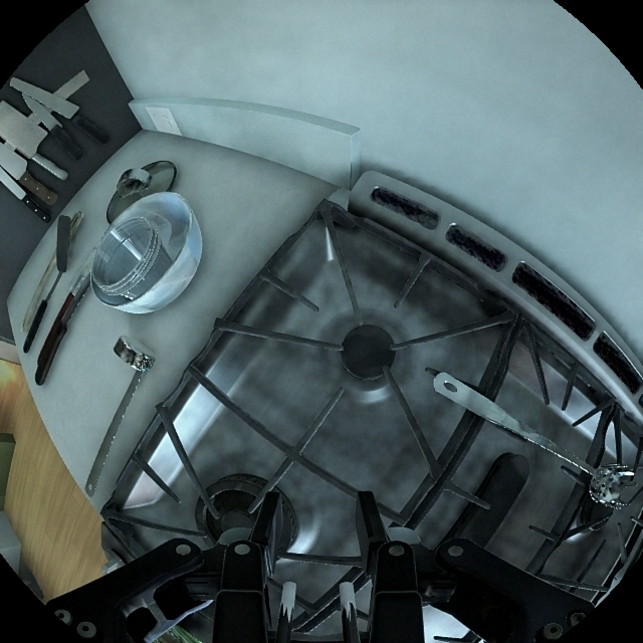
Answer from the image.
| the silver utensil located at (138, 357) lateral side vs the fingertips | Left. |
| the spaghetti server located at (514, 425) left/right of gripper | Right. |
| the spaghetti server offset from the gripper tips along pointing direction | 10.0 centimetres. |
| the surface at (585, 315) lateral side vs the fingertips | Right. |
| TCP lateral offset to the surface at (316, 13) | Left by 0.4 centimetres. |
